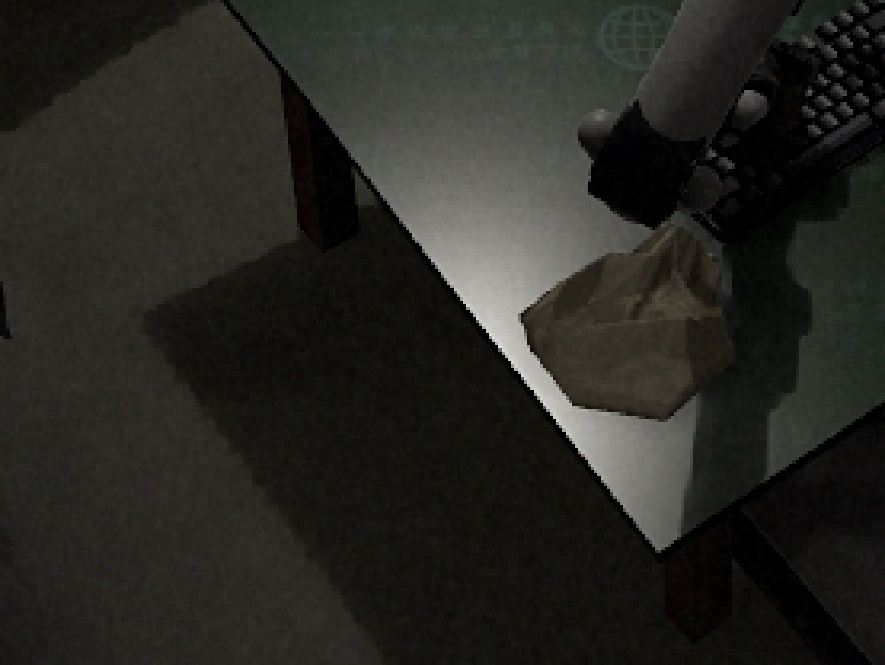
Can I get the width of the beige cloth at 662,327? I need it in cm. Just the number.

17

